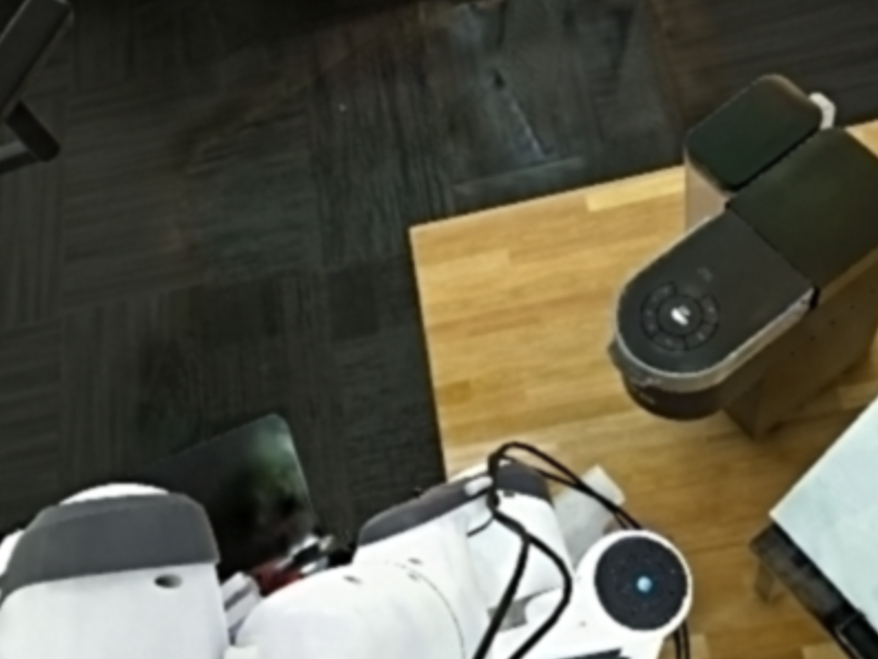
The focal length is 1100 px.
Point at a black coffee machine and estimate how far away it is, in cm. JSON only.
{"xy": [754, 282], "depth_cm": 97.0}
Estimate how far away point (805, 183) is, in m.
1.000
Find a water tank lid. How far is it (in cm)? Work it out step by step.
Position in the image: (779, 127)
Edge pixels: (701, 171), (803, 93)
Apparent span = √((803 - 701)² + (171 - 93)²) = 128 px
True span ≈ 12.3 cm
Distance from the camera = focal length · true span / apparent span = 1100 · 12.3 / 128 = 105.7 cm
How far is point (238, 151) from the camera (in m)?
2.492
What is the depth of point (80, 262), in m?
2.455
